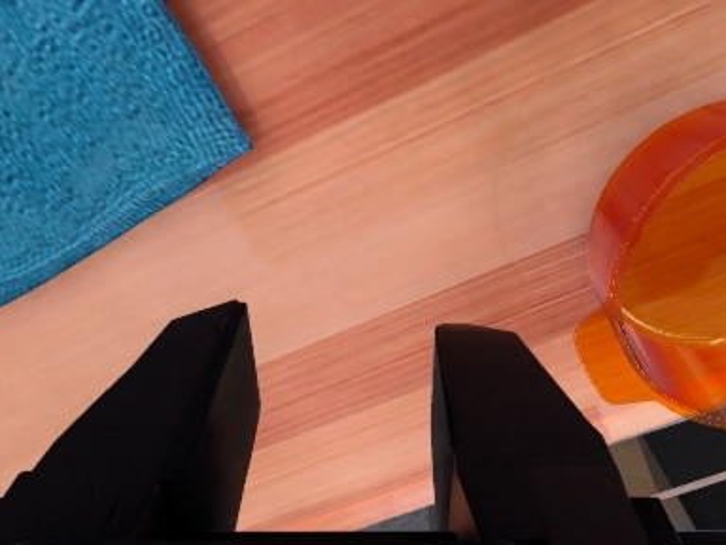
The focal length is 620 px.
Are the camera and point (190, 33) separated by more than 300 millimetres? Reply YES or NO. NO.
the depth at point (203, 366)? About 82 millimetres.
Which of these is closer to the viewer: point (182, 491) or point (197, 279)? Point (182, 491).
I'd like the distance from the camera to point (316, 441). About 221 millimetres.
Quick one: depth of point (55, 229)? About 180 millimetres.
